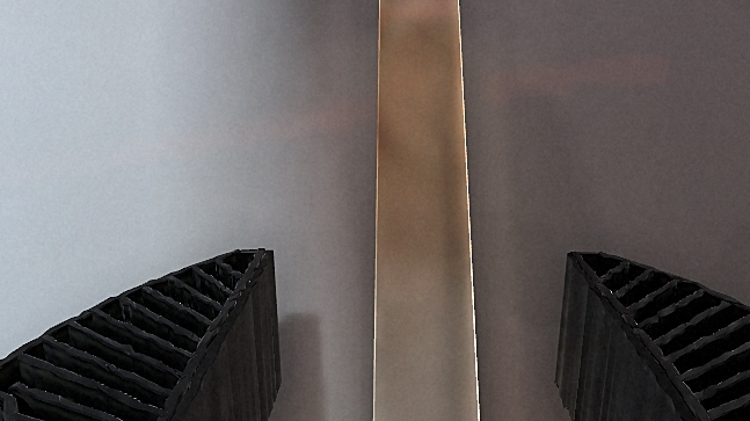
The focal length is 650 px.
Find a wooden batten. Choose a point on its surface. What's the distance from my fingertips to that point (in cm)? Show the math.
Where the fingertips would meet: pixel (418, 313), depth ≈ 11.3 cm
Wooden batten: pixel (434, 223), depth ≈ 11.9 cm
Forward = object depth - fingertip depth = 11.9 - 11.3 = 0.6 cm
Right of the fingertips ≈ 0.3 cm
Down from the fingertips ≈ -1.5 cm
Total distance = √(forward² + right² + down²) = √(0.6² + 0.3² + (-1.5)²) = 1.6 cm
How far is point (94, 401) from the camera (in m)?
0.071
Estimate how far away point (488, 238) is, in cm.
13.7
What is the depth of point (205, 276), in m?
0.096
